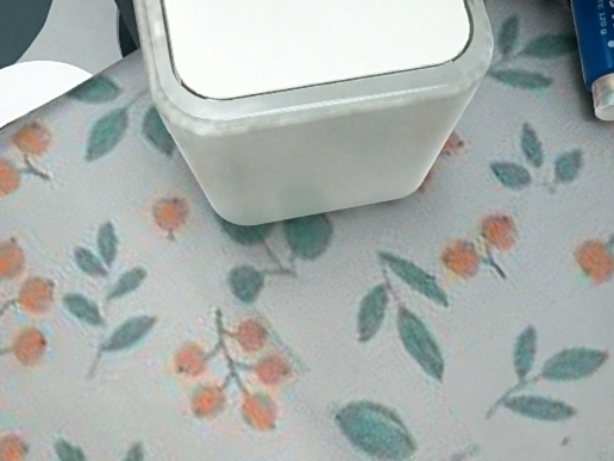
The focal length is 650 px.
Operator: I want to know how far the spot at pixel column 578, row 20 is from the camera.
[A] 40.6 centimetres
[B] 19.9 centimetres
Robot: A
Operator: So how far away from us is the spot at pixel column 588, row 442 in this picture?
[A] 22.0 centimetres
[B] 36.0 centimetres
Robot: B
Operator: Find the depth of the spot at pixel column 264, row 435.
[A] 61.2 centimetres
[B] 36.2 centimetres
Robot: B
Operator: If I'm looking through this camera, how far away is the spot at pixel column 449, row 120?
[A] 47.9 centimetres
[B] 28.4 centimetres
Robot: B
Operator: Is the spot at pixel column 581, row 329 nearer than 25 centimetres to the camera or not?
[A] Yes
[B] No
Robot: B
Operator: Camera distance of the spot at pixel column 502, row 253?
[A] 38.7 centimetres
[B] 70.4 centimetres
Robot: A
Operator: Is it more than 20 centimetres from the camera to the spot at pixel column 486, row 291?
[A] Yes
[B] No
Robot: A
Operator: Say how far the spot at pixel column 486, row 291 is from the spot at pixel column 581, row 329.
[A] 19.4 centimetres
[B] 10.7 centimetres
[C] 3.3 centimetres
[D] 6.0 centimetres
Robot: D
